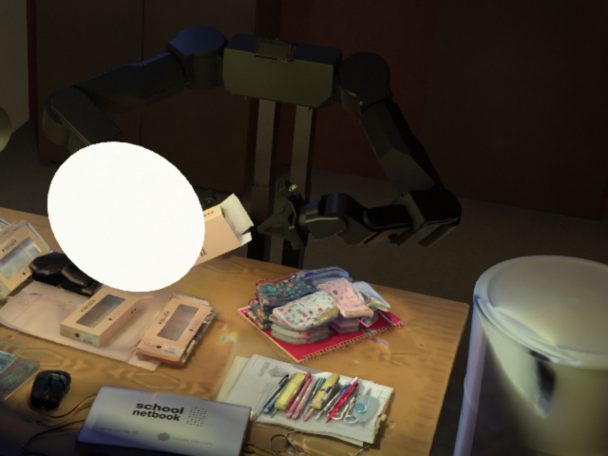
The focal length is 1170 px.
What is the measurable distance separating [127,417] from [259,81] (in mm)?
884

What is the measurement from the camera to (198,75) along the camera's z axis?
9.005 ft

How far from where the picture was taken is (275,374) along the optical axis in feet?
8.057

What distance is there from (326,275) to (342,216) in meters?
0.354

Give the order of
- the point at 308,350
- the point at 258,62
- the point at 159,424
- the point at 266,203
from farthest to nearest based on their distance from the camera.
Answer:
the point at 266,203 → the point at 258,62 → the point at 308,350 → the point at 159,424

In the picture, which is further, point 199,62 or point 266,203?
point 266,203

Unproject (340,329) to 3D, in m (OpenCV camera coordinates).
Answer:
(0.081, 0.225, 2.597)

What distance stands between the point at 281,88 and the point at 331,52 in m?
0.144

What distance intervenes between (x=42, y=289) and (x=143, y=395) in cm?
48.2

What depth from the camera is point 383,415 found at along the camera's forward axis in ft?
7.649

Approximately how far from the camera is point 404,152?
2.602 meters

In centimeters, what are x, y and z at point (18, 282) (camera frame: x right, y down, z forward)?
(-64.5, 12.4, 264.4)

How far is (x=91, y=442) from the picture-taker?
7.098 ft

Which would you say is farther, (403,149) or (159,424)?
(403,149)

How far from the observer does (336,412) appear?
2.355 m

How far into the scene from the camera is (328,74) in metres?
2.678

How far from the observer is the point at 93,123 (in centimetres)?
255.7
